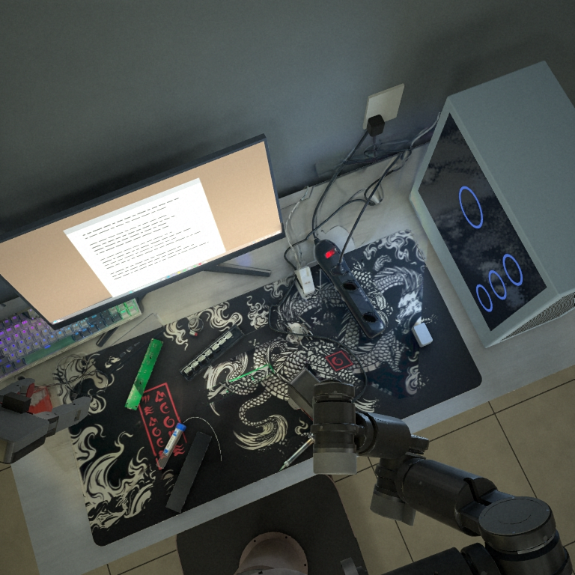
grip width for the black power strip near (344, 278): 5 centimeters
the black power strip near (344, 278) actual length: 26 centimeters
